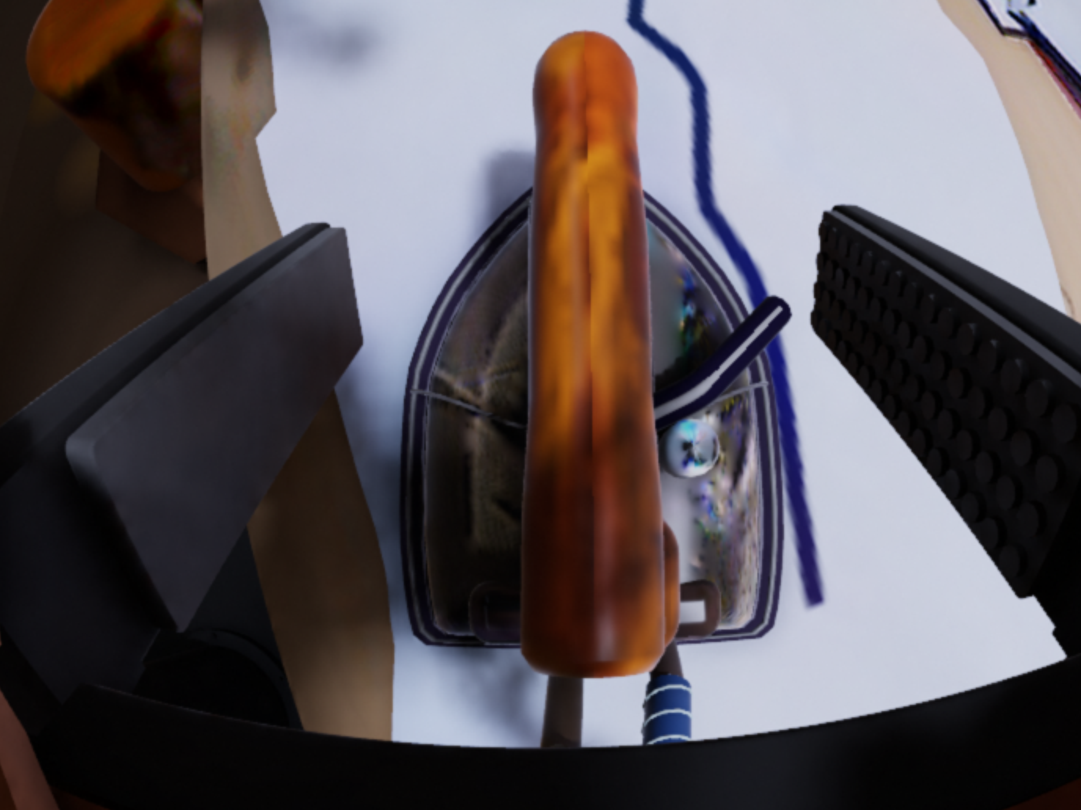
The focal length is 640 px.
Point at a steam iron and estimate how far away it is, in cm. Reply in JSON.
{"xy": [571, 391], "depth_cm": 13.3}
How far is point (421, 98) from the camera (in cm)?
29.7
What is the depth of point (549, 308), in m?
0.142
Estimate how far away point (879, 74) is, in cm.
29.7
